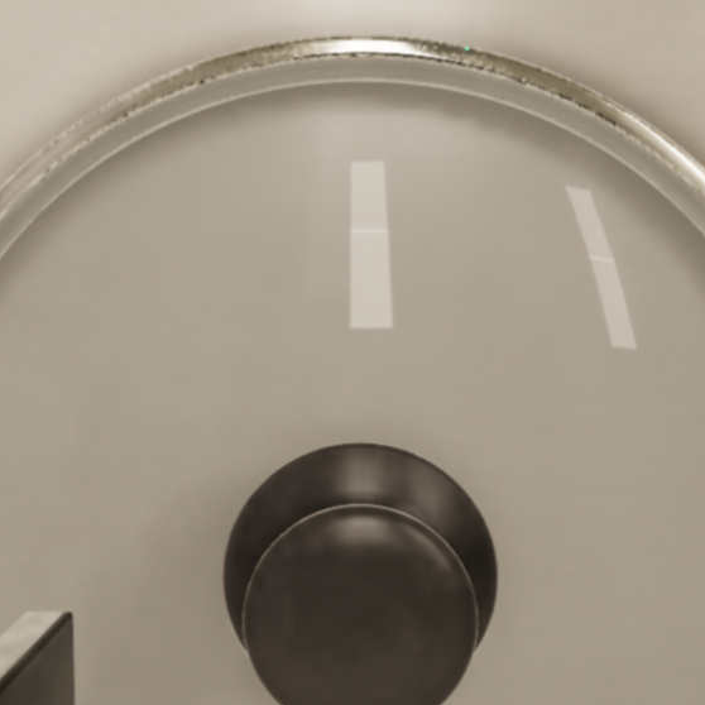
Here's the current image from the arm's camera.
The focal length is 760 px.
[request] Guess how far point (431, 685) is from the lens. Answer in centimeters. Leave out the unit.
[reply] 13.7
[request] Guess how far point (254, 627) is from the lens. Answer in centimeters. Leave out the unit.
[reply] 13.7
[request] Guess how far point (313, 696) is from the lens. Answer in centimeters. Leave out the unit.
[reply] 13.6
[request] Guess how far point (4, 679) is from the lens. Answer in centimeters. Leave out the unit.
[reply] 7.9
[request] Guess how far point (274, 608) is from the lens. Answer in centimeters. Leave out the unit.
[reply] 13.6
[request] Guess how far point (631, 106) is from the lens. Answer in centimeters. Leave out the unit.
[reply] 18.7
